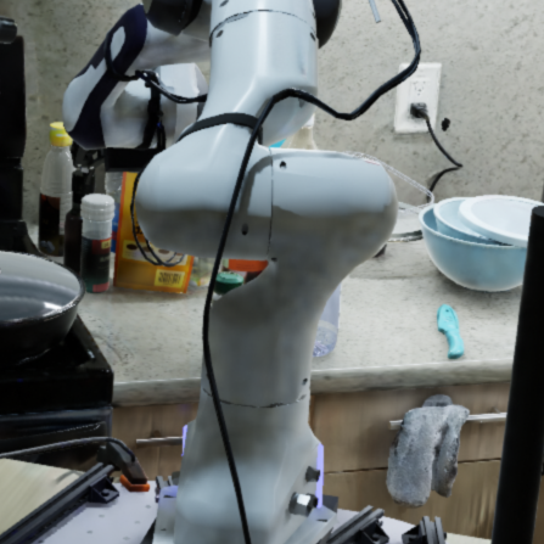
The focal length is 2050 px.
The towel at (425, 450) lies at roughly 2.82 metres from the camera.
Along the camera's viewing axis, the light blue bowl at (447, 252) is 3.04 metres out.
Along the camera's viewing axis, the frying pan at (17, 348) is 2.53 metres out.
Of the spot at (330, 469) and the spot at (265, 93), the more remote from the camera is the spot at (330, 469).
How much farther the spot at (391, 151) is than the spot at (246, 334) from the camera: 1.35 metres.
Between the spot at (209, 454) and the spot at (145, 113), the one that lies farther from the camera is the spot at (145, 113).
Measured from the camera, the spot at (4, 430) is 2.54 metres away.
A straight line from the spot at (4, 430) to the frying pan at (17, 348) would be 0.10 metres long.
